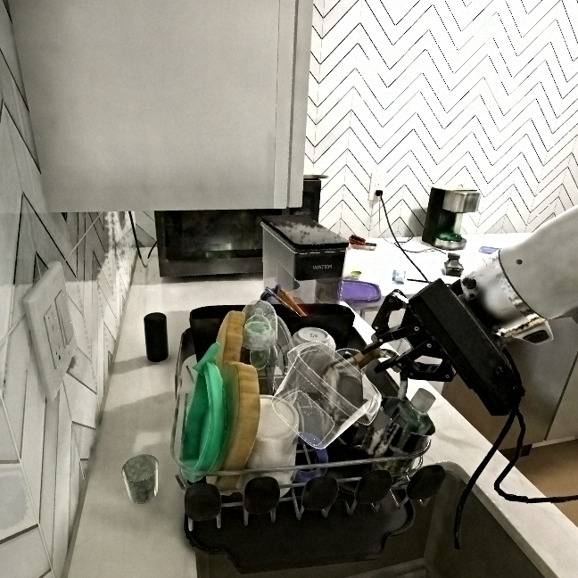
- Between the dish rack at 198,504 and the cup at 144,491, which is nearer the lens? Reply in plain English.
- Should be the dish rack.
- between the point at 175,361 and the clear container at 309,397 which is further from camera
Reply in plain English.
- Probably the point at 175,361.
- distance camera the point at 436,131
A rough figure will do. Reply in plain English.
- Close to 181 cm.
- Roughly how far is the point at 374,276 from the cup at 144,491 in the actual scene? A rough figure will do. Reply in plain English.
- About 107 cm.
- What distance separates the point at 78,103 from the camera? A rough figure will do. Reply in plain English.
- Looks like 43 cm.
